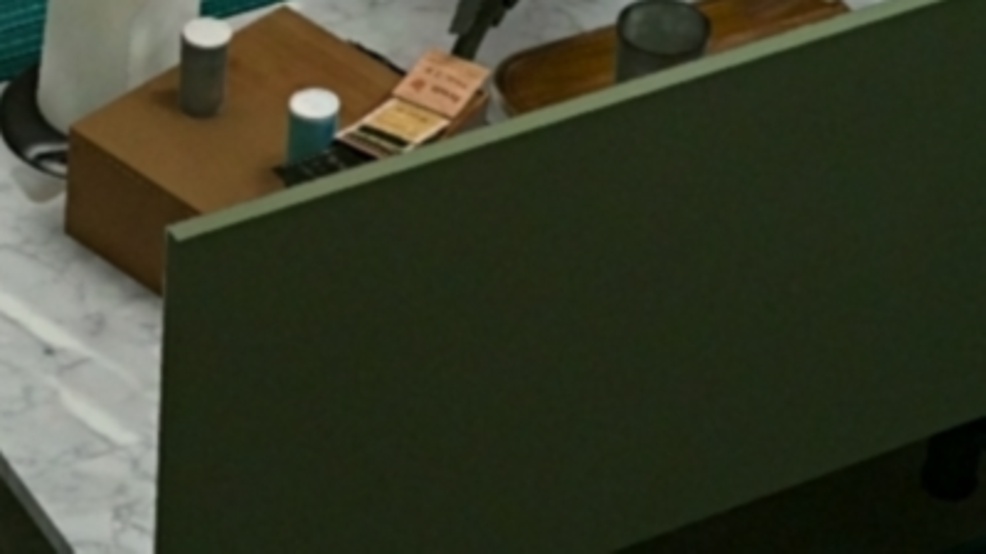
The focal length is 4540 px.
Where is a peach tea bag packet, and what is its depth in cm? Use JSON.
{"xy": [440, 70], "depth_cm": 418.1}
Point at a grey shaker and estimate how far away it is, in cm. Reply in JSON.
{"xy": [200, 77], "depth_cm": 416.7}
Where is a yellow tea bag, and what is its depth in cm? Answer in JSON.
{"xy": [400, 119], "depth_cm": 410.4}
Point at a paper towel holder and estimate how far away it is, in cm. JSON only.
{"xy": [40, 156], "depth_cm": 432.7}
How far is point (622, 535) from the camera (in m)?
4.04
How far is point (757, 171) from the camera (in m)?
3.84
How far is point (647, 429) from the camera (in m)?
3.97
